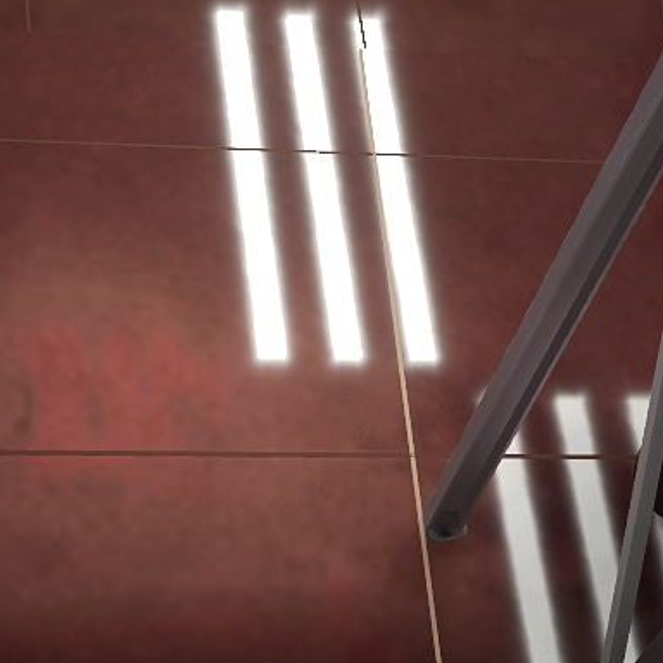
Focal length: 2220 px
**What's the spatial distance between the spot at pixel (534, 366) and the spot at pixel (472, 603) in metres?**
approx. 0.31 m

**What's the spatial distance between the spot at pixel (389, 622) and the spot at pixel (658, 218) in metres?**
approx. 0.65 m

**What's the spatial distance between the spot at pixel (441, 444) and the spot at pixel (19, 574) in metres?**
approx. 0.48 m

**How far does the camera sit from the spot at pixel (441, 444) in metres?**
approx. 2.38 m

**distance from camera to the spot at pixel (534, 366) in metres?**
approx. 2.11 m

**In terms of depth, which comes first from the camera: the spot at pixel (19, 574) or the spot at pixel (658, 218)?**
the spot at pixel (19, 574)

**depth from camera for the spot at pixel (472, 603)
I need it in metres.**
approx. 2.28 m

